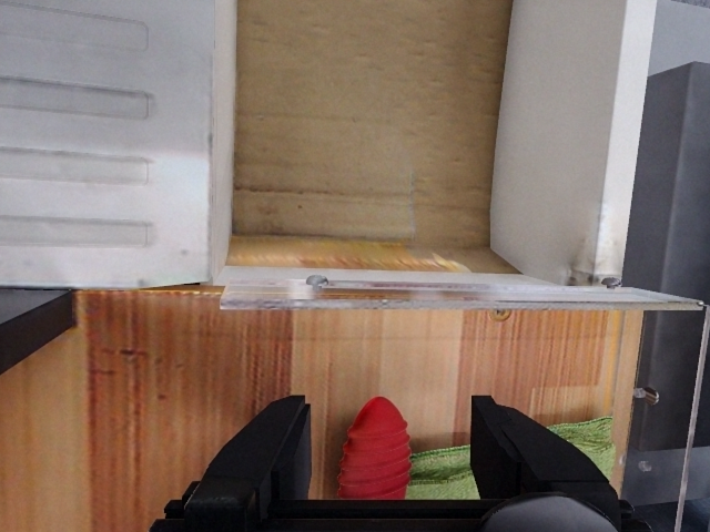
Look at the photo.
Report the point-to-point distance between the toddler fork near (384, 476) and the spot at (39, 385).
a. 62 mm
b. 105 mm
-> b.
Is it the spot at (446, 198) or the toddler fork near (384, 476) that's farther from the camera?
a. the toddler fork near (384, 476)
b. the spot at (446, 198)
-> b.
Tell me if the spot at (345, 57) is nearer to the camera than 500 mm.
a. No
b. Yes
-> b.
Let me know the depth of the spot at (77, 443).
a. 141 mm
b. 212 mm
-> a.
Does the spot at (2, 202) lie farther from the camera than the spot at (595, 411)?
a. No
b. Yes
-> a.
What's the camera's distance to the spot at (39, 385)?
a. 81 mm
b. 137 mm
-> b.
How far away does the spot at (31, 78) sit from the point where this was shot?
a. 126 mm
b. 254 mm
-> a.
